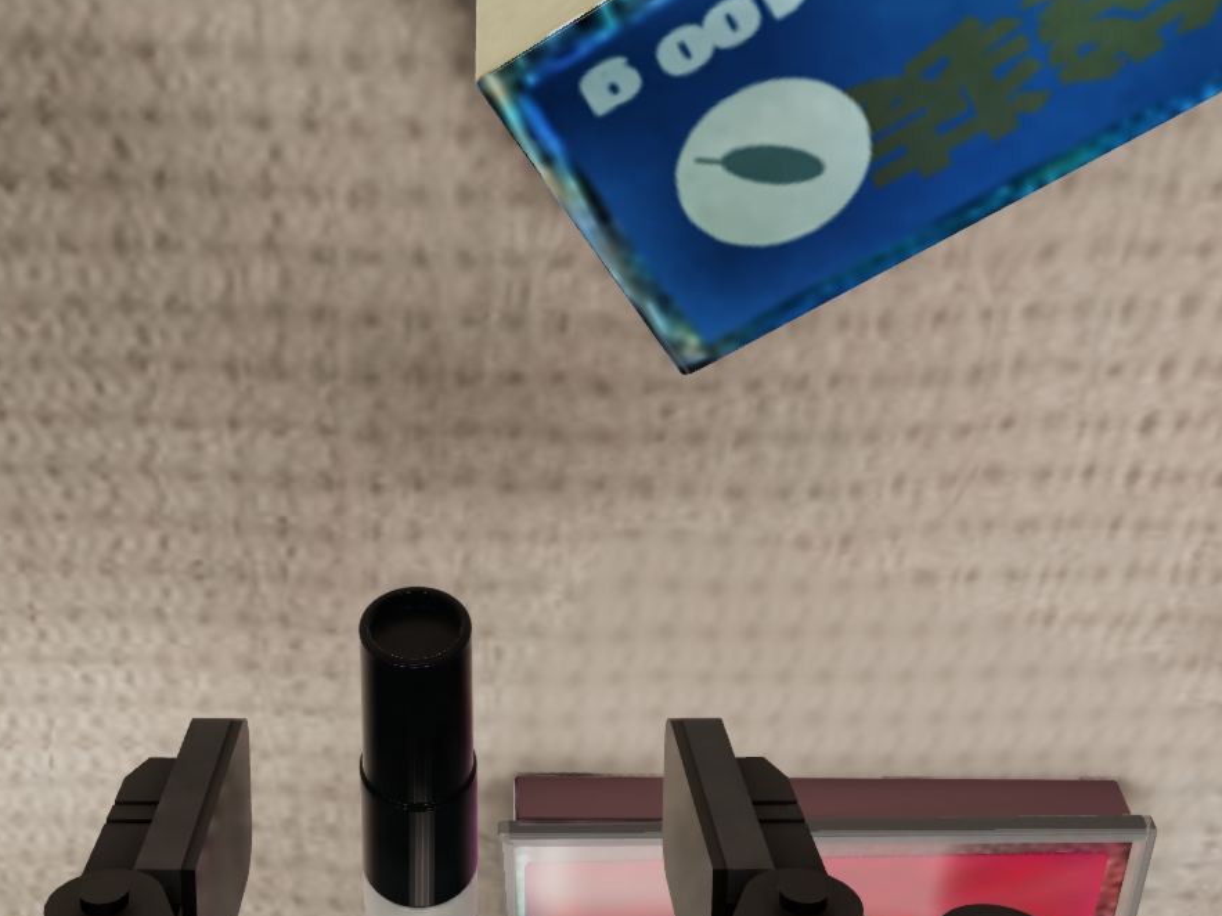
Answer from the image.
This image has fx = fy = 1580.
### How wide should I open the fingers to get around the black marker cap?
about 1.4 cm

